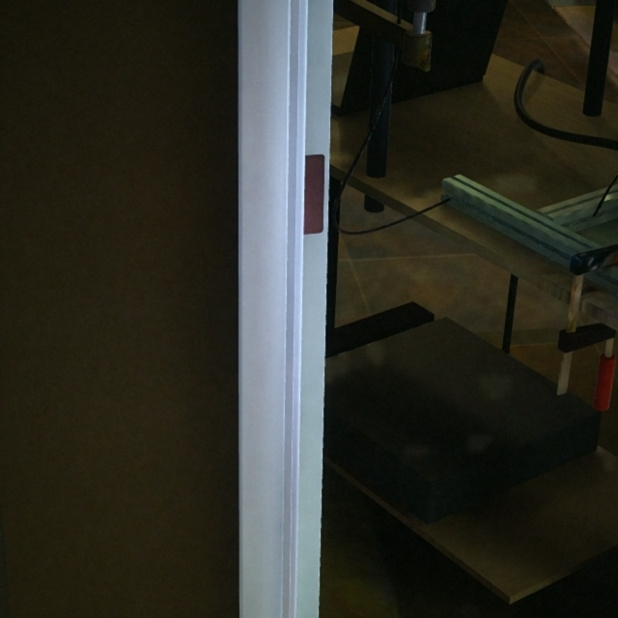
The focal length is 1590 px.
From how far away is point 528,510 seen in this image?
2867mm

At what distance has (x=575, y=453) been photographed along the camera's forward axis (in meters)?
3.003

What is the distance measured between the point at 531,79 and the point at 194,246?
5.252 ft

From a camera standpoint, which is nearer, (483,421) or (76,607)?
(76,607)

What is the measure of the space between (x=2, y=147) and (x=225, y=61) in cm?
21.7

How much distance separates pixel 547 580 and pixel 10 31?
1627mm

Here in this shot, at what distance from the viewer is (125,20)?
1.402m

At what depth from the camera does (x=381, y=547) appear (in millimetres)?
2927

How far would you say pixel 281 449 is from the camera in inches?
63.47

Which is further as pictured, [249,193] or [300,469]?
[300,469]

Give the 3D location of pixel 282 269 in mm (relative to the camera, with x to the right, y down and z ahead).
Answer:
(-25, -37, 1516)

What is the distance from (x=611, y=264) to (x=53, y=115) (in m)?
1.031

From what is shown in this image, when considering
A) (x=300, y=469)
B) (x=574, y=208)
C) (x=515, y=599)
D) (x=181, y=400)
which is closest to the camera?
(x=181, y=400)

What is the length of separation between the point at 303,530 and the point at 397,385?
1.233 m

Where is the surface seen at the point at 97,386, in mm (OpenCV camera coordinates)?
(-210, 77, 1571)

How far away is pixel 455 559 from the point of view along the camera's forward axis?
9.009ft

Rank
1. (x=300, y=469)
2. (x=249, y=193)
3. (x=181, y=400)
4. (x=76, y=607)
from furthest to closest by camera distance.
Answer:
1. (x=300, y=469)
2. (x=76, y=607)
3. (x=181, y=400)
4. (x=249, y=193)

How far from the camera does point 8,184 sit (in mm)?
1458

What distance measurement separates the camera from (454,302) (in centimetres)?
378.9

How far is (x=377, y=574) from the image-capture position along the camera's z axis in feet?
9.367

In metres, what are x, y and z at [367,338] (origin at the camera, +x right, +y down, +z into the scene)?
(0.126, 0.064, 3.431)

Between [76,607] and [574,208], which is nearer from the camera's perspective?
[76,607]

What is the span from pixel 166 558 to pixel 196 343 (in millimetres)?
262
